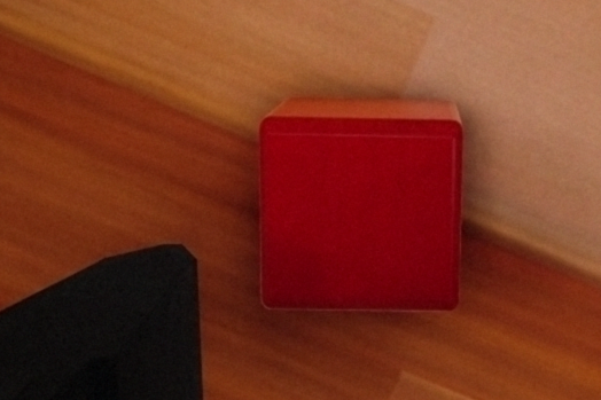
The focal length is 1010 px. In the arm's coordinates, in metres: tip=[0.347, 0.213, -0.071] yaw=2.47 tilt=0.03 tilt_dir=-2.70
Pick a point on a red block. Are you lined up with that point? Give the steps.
Red block: at (361, 186)
Going straight down, the gripper lands at: (410, 291)
Error right in the image ≈ -0.006 m
Error up in the image ≈ 0.016 m
Image right, in the arm's axes = (cos(yaw), sin(yaw)) = (cos(2.47), sin(2.47)) = (-0.783, 0.622)
Image up, in the arm's axes = (-sin(yaw), cos(yaw)) = (-0.622, -0.783)
Move = error right × image right + error up × image up = -0.006 × (-0.783, 0.622) + 0.016 × (-0.622, -0.783) = (-0.005, -0.016) m
New position = tip + move = (0.347, 0.213) + (-0.005, -0.016) = (0.342, 0.197) m
Length of the move = √((-0.005)² + (-0.016)²) = 0.017 m
Lined up (within 0.02 m)? 0.017 < 0.02, so yes
